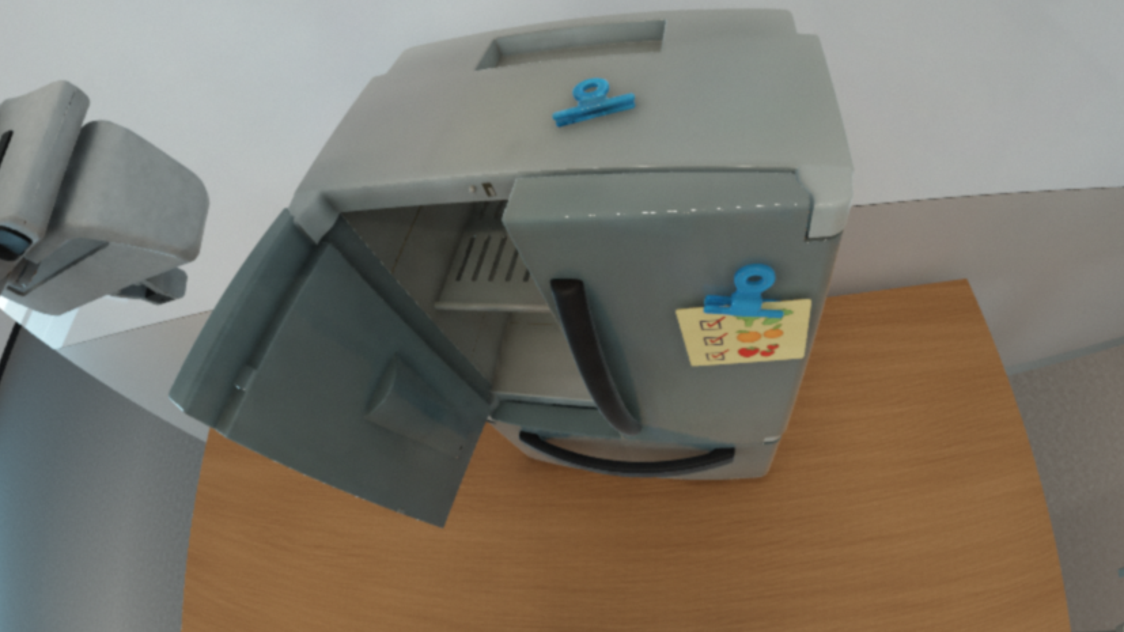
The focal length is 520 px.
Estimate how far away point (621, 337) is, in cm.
36.6
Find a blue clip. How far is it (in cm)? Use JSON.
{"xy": [742, 306], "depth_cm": 30.4}
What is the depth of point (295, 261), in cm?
31.9
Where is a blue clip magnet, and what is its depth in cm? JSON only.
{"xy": [597, 105], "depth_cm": 29.7}
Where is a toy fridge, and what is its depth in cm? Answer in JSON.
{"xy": [364, 335], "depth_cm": 38.4}
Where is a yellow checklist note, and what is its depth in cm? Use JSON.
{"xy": [760, 339], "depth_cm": 34.5}
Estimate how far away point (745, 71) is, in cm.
30.8
